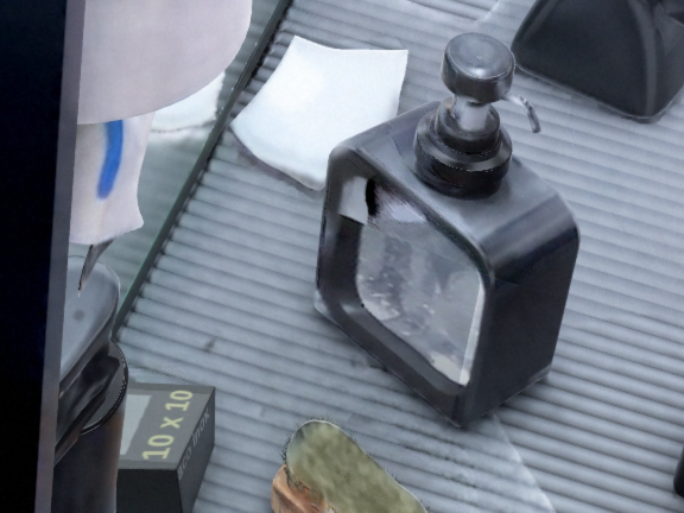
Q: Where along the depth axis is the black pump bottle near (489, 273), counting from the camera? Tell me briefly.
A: It's roughly 4.0 feet from the lens.
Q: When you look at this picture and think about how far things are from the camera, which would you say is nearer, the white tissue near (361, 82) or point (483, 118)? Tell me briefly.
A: Point (483, 118) is nearer the lens.
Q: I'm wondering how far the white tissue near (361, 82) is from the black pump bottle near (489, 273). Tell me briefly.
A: About 0.8 feet apart.
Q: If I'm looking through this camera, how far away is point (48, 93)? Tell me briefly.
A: 2.4 feet.
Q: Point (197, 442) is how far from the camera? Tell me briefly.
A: Looks like 4.1 feet.
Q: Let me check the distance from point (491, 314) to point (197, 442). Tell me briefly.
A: Around 0.4 feet.
